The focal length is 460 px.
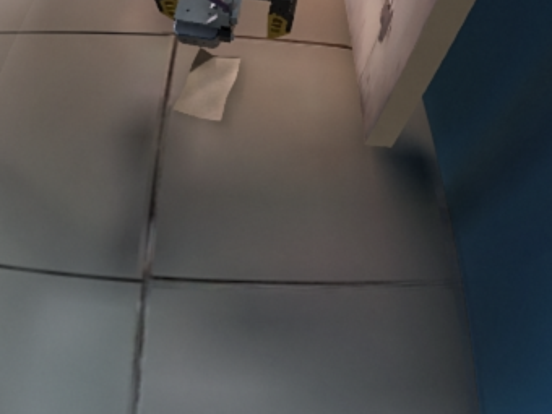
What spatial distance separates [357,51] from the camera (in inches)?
21.24

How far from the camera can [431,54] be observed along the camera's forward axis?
36.4 cm

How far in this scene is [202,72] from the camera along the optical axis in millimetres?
533

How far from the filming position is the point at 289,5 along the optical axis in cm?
41.0

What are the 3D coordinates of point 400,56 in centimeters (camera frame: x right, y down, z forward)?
(11.5, -13.6, 39.4)

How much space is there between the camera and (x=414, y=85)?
0.403 metres

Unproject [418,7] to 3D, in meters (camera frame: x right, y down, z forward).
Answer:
(0.121, -0.166, 0.348)

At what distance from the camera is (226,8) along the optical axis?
343 millimetres

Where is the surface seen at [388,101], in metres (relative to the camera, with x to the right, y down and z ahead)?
(0.110, -0.100, 0.427)

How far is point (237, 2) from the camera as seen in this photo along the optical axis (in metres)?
0.349

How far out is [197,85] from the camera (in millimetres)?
524

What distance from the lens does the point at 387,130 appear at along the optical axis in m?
0.472
